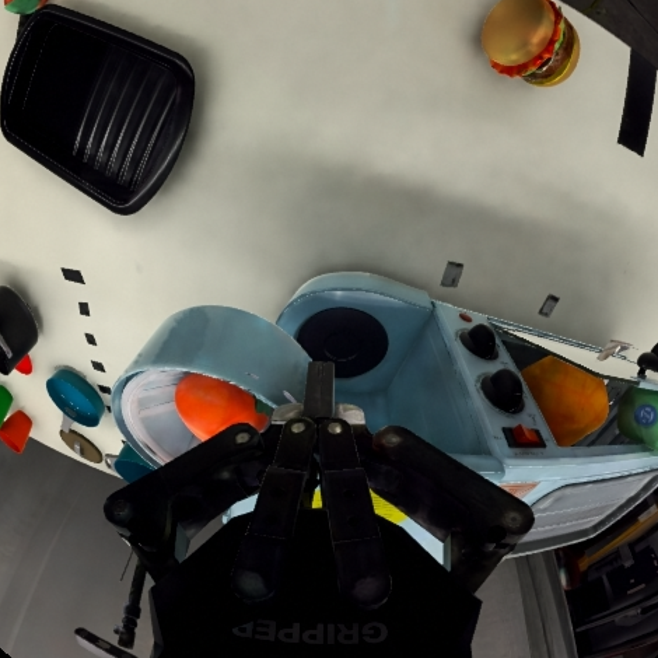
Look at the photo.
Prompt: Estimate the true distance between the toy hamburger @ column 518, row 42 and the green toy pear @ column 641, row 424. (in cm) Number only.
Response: 30.8

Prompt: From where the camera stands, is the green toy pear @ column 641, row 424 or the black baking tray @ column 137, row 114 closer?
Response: green toy pear

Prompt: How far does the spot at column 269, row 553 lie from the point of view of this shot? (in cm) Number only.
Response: 6.8

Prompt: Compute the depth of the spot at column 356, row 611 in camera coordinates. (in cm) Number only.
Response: 6.0

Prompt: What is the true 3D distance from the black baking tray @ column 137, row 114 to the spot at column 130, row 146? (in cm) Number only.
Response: 3.1

